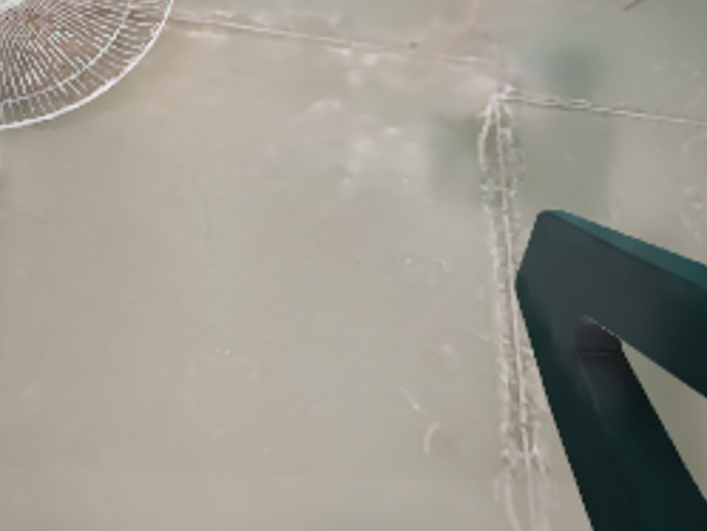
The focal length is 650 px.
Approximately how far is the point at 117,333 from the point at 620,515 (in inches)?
22.49

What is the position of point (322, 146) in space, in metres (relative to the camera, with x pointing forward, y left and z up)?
(0.705, 0.037, 0.131)

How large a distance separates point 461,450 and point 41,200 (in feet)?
1.593

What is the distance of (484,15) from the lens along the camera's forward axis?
814mm

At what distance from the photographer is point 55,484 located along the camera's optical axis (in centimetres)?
55.9

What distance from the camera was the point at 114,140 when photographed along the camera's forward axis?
24.20 inches

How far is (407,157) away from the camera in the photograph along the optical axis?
74.3cm

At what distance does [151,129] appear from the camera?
631mm

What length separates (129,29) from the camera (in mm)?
635

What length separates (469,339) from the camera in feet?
2.426

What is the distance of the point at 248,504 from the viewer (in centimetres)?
62.5

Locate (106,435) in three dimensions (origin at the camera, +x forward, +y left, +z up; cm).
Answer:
(58.0, 22.7, -15.5)

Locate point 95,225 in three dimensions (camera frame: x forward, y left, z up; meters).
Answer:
(0.597, 0.253, 0.037)

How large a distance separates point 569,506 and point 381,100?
0.457 metres

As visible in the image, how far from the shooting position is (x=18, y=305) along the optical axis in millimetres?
561
